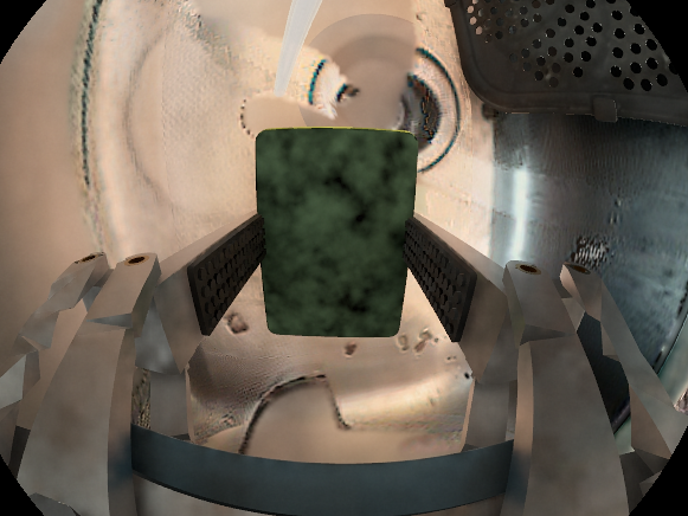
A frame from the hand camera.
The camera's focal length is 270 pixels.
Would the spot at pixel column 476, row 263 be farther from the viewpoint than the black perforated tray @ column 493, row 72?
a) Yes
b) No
b) No
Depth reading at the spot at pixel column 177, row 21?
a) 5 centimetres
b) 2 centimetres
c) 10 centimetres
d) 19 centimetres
c) 10 centimetres
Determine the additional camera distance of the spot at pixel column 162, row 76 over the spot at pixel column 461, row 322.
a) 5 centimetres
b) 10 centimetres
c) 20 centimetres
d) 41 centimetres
a) 5 centimetres
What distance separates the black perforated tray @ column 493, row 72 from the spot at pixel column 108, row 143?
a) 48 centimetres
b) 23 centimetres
b) 23 centimetres
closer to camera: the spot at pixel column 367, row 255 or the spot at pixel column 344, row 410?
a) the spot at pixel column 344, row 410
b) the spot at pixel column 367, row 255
b) the spot at pixel column 367, row 255
